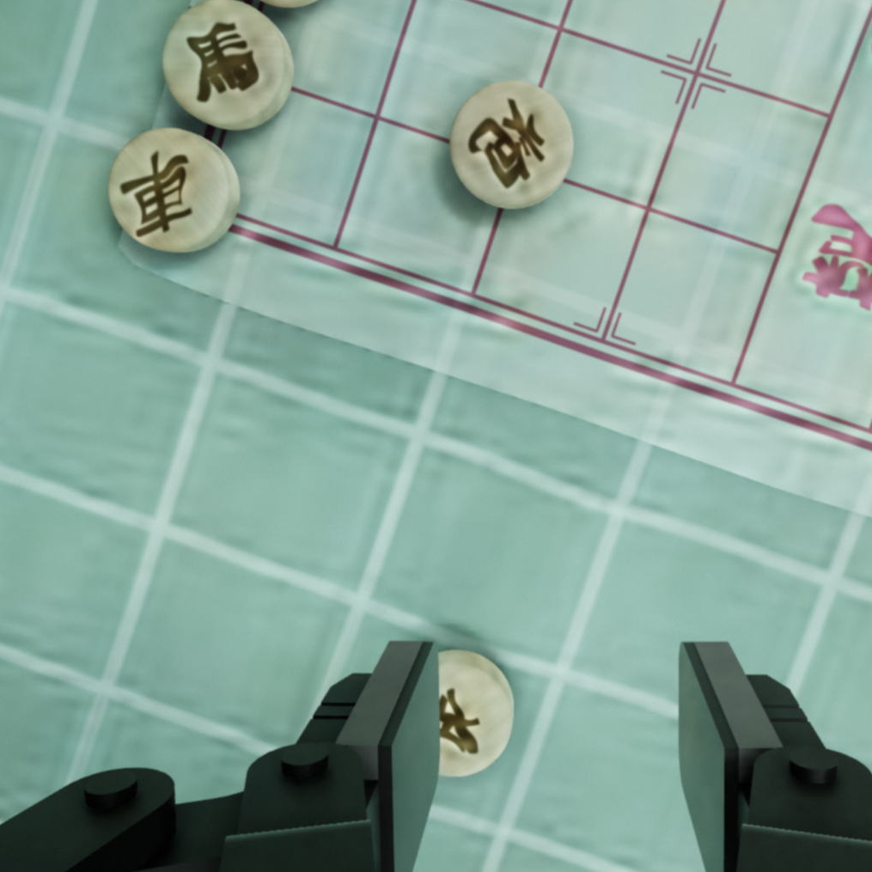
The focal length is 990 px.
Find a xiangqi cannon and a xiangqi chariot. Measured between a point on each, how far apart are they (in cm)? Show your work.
Xiangqi cannon: at (516, 138), depth ≈ 19.9 cm
Xiangqi chariot: at (197, 185), depth ≈ 20.2 cm
Difference in the image plane ≈ 6.5 cm
Depth difference = 20.2 - 19.9 = 0.3 cm
Total distance = √(difference in the image plane² + depth difference²) = √(6.5² + 0.3²) = 6.5 cm
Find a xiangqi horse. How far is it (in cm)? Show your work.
Pixel: (215, 73)
Edge pixels: (183, 108), (271, 21)
Size in the image = √((271 - 183)² + (108 - 21)²) = 124 px
True size ≈ 2.5 cm
Depth = focal length × true size / size in the image = 990 × 2.5 / 124 = 20.0 cm
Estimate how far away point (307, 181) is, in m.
0.213
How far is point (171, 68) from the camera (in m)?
0.200
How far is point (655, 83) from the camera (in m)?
0.208
